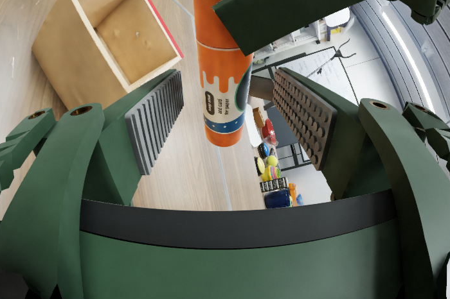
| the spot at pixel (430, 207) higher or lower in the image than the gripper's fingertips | lower |
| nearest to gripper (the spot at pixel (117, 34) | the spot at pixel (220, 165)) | spot at pixel (117, 34) |
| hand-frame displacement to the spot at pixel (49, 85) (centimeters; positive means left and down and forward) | [18.0, -0.3, 3.4] |
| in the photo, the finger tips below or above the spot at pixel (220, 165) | above |
